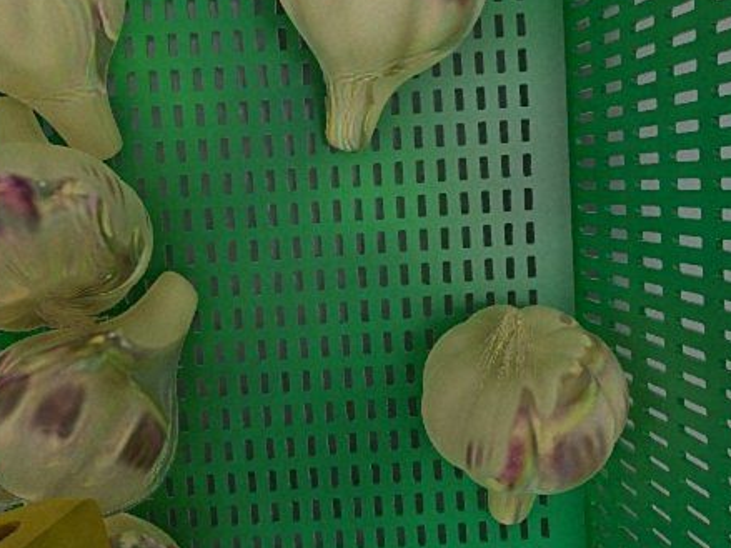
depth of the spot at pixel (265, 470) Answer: 10.6 in.
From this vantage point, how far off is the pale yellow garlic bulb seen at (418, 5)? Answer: 7.6 in.
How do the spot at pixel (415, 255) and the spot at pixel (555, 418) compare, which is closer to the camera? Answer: The spot at pixel (555, 418).
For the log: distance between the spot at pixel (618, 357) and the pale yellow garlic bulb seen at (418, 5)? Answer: 4.9 in.
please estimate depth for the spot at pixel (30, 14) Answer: 7.8 in.
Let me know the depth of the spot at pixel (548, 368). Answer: 8.1 in.
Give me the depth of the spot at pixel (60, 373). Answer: 8.4 in.
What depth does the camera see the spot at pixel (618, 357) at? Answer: 9.0 in.
